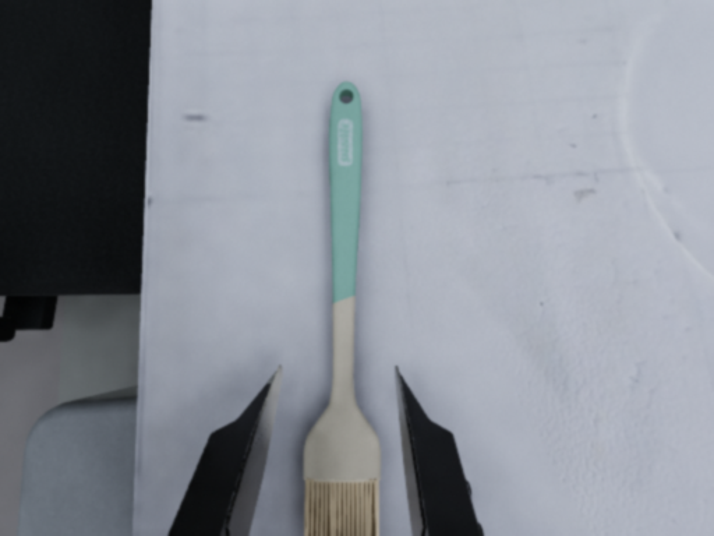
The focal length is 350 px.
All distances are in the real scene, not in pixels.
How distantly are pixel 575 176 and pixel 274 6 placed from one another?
0.582 feet

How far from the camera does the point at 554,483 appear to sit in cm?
14.6

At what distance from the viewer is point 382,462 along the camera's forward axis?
0.148m

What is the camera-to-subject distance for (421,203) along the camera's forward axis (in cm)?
16.8

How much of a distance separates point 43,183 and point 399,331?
0.447 metres

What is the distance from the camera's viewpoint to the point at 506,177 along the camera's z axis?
0.170 meters

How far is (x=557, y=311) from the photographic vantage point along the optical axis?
159mm

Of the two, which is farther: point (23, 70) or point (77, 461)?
point (77, 461)

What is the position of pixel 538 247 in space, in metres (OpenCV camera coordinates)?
(0.084, -0.009, 0.164)

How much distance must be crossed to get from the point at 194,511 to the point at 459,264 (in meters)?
0.131

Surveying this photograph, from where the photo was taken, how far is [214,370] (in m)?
0.155

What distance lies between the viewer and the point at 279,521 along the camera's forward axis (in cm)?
14.4

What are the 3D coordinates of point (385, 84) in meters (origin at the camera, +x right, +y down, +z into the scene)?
(0.014, -0.093, 0.179)

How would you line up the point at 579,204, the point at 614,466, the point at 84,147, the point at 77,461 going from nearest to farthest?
the point at 614,466 → the point at 579,204 → the point at 84,147 → the point at 77,461

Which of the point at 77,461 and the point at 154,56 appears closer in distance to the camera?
the point at 154,56

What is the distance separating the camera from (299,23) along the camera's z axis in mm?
186

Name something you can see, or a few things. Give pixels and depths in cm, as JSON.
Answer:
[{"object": "green handled basting brush", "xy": [352, 438], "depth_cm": 14.2}]

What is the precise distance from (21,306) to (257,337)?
45.6 centimetres
